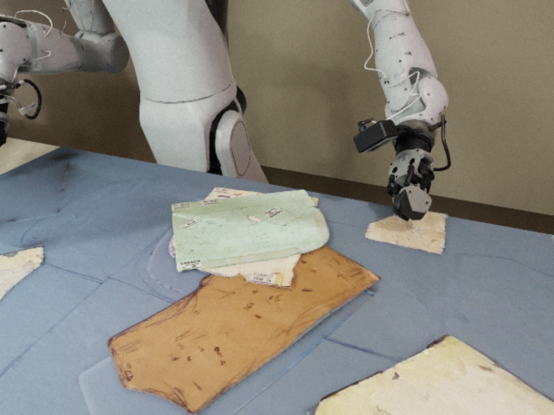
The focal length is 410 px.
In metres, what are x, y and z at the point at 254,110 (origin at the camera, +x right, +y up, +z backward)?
(-0.149, 0.633, -2.670)

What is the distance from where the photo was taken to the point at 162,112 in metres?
0.920

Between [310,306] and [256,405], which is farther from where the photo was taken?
[310,306]

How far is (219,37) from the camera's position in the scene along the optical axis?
2.892 ft

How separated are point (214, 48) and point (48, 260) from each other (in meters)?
0.536

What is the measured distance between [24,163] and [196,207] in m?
0.459

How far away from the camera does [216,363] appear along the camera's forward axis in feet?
1.519

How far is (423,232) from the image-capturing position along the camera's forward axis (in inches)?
28.00

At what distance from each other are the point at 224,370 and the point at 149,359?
0.289ft

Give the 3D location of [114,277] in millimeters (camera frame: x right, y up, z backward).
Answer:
(-233, -101, -591)

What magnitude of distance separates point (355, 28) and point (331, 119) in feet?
1.744

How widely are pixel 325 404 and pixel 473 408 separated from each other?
0.152 meters

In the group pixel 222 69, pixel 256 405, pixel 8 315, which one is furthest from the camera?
pixel 222 69

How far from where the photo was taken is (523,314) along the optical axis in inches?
21.45

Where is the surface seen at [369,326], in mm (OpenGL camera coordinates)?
(117, -151, -520)

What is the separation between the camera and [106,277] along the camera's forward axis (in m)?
0.592

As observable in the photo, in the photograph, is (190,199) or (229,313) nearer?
(229,313)

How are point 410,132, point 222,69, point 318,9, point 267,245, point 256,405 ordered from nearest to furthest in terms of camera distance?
point 256,405
point 267,245
point 410,132
point 222,69
point 318,9

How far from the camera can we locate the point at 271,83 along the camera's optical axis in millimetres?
2545

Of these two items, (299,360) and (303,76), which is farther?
(303,76)

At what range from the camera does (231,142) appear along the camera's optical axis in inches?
39.38

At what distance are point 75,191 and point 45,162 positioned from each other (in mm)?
189

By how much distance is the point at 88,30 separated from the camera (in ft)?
3.348
